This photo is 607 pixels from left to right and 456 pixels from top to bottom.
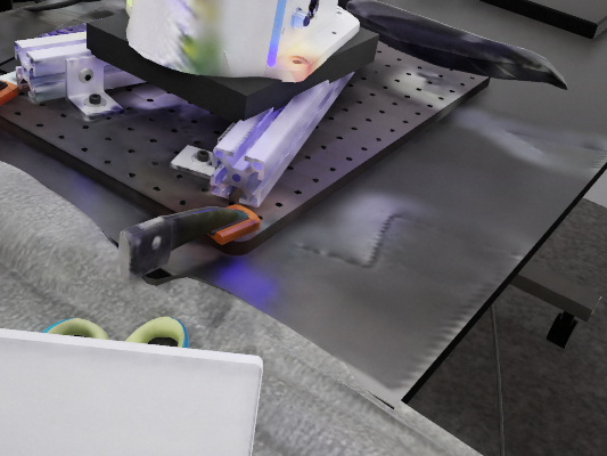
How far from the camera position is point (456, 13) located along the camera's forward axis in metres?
1.086

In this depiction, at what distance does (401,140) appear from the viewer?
74.8cm

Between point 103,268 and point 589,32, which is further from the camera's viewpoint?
point 589,32

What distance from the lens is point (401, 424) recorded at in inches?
18.31

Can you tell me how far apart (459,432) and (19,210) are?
3.543 ft

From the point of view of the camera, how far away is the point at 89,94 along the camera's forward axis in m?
0.712

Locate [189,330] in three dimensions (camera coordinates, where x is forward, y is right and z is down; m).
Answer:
(0.516, -0.071, 0.064)

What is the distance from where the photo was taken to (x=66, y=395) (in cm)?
34.0

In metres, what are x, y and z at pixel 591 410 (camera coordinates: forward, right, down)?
(1.555, 0.543, 0.345)

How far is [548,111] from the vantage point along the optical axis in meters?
0.869

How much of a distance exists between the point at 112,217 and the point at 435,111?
351 millimetres

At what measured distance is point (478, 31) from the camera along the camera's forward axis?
3.415 ft

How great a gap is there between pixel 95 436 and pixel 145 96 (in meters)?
0.442

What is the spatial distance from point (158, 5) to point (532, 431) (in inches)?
44.82

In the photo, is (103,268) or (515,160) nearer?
(103,268)

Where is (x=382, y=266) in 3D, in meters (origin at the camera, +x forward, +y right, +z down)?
(0.597, 0.057, 0.028)

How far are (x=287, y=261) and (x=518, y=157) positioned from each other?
0.296m

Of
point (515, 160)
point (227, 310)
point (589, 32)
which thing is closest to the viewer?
point (227, 310)

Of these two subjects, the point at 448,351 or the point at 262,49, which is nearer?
the point at 448,351

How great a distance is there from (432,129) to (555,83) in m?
0.123

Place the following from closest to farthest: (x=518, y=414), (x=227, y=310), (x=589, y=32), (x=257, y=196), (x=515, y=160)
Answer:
(x=227, y=310)
(x=257, y=196)
(x=515, y=160)
(x=589, y=32)
(x=518, y=414)

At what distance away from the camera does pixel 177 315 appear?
0.524 m

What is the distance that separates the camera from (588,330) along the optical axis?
69.15 inches
